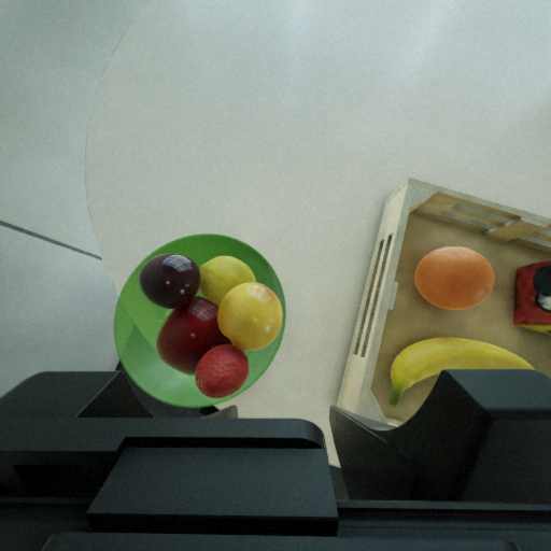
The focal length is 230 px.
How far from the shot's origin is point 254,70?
0.364 meters

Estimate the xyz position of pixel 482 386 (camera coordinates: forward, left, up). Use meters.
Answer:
(0.042, -0.037, -0.020)

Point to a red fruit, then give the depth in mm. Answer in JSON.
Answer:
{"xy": [221, 367], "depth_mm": 180}

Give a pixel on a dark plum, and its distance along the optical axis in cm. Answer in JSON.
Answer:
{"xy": [161, 278], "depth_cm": 19.4}

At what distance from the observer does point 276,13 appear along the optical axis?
1.269 ft

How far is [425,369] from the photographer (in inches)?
9.71

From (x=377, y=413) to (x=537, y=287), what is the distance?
24.8cm

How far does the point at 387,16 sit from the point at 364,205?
0.349 metres

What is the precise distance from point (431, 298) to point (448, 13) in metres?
0.505

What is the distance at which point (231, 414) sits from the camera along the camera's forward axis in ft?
0.420

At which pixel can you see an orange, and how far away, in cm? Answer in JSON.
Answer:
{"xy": [462, 282], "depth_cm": 23.6}

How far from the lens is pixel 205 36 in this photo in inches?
14.73

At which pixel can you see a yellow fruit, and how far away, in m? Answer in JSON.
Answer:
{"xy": [251, 319], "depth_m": 0.190}

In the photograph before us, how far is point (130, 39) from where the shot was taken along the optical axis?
1.210 feet

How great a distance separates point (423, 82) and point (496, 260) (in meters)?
0.298

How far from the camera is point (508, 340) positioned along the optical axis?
29.2cm

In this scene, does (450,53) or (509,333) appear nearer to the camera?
(509,333)

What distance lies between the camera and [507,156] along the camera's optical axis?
348 mm

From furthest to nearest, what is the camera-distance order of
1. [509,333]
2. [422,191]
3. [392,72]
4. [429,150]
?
[392,72] > [429,150] > [509,333] > [422,191]

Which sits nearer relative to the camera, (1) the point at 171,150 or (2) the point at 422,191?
(2) the point at 422,191

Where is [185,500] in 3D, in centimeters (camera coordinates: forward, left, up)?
(2.8, 1.1, -2.7)
